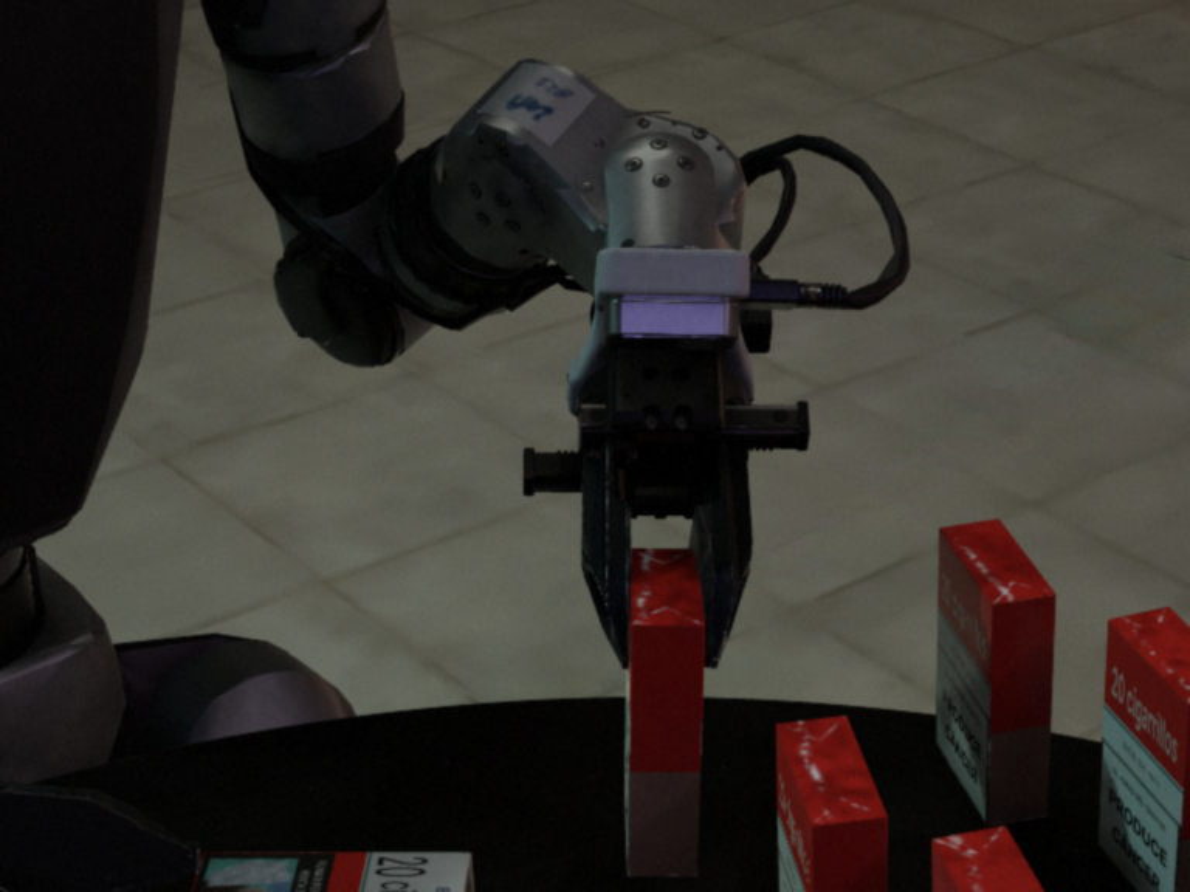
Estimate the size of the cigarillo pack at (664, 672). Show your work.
Physical span ≈ 10.5 cm
Edge pixels: (659, 876), (668, 548)
Span in the image = √((668 - 659)² + (876 - 548)²) = 328 px
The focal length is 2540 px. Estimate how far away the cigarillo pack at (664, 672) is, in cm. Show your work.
Distance = focal length × physical span / span in the image = 2540 × 10.5 / 328 = 81.3 cm
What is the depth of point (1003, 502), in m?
2.60
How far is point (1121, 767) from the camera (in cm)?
84.7
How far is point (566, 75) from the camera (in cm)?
90.4
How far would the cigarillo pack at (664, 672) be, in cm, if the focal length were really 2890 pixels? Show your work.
Distance = focal length × physical span / span in the image = 2890 × 10.5 / 328 = 92.5 cm
